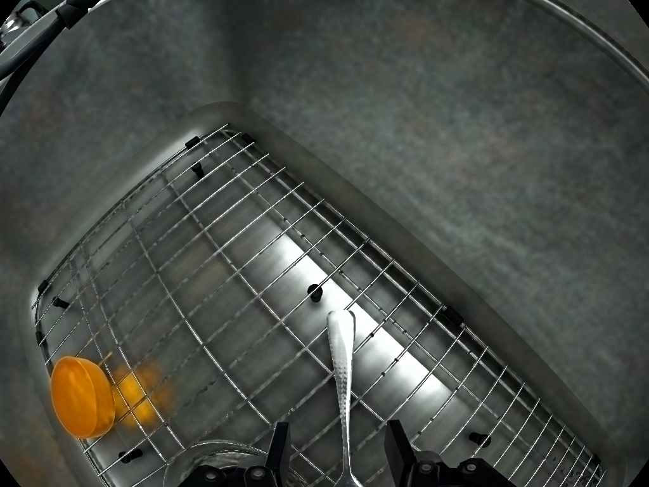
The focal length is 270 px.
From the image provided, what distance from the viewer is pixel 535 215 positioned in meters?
0.106

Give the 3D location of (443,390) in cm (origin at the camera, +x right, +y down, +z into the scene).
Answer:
(9.9, 12.3, 18.5)

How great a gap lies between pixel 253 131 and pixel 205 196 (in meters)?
0.090

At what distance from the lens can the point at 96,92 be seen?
16.6 centimetres

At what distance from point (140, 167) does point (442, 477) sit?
37.9 centimetres

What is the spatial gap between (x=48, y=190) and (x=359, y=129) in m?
0.324

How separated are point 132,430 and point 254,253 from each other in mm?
220

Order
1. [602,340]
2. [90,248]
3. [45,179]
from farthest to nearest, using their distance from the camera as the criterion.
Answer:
[90,248] > [45,179] > [602,340]

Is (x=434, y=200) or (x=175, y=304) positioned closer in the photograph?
(x=434, y=200)

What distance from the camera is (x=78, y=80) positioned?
142mm

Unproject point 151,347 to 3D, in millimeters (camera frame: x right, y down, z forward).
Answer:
(-163, 97, 203)

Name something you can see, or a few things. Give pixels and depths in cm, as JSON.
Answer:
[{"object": "fork", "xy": [338, 343], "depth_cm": 17.9}, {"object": "sink rack", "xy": [481, 440], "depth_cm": 14.5}]

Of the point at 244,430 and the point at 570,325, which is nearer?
the point at 570,325

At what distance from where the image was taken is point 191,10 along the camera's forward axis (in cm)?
16.7

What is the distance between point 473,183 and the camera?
128mm

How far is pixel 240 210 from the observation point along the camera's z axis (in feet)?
0.838

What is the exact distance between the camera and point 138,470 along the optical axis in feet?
0.482

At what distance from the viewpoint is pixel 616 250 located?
0.072 m
